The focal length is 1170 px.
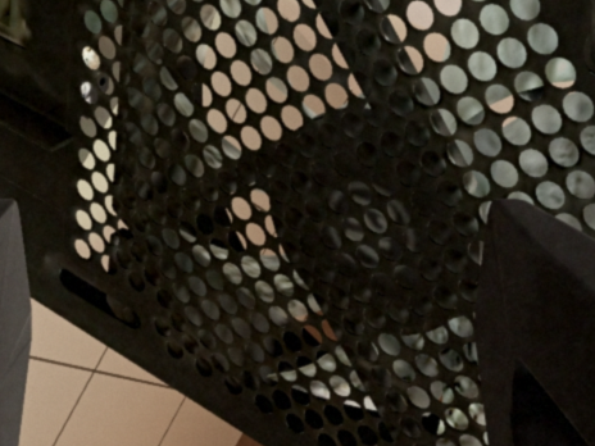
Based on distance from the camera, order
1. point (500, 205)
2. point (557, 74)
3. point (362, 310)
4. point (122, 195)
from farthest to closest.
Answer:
1. point (122, 195)
2. point (362, 310)
3. point (557, 74)
4. point (500, 205)

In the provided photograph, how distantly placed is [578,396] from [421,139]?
0.124m

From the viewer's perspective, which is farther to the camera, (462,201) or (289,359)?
(289,359)

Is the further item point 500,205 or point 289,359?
point 289,359

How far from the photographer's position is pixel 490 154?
20.7 centimetres

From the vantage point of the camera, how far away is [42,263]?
10.70 inches

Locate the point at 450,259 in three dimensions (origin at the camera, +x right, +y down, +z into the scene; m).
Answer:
(0.026, 0.006, 0.204)

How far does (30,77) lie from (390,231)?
3.52 inches

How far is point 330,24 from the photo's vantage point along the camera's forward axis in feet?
0.647

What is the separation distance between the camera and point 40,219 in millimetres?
265

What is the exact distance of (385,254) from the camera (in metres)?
0.212

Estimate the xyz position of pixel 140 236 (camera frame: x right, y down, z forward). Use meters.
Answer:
(-0.033, 0.003, 0.245)

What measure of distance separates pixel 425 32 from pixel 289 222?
0.054 metres

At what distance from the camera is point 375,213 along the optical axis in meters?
0.209

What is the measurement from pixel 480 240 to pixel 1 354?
0.378 ft

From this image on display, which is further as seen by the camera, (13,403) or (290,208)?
(290,208)

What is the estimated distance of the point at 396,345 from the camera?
0.784 ft

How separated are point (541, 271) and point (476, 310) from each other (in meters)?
0.024

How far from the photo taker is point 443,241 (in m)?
0.203

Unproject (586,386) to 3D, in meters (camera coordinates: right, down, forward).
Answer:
(0.018, 0.010, 0.073)

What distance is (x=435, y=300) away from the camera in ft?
0.675

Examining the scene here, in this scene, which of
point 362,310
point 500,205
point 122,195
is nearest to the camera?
point 500,205

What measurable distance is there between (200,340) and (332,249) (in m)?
0.050
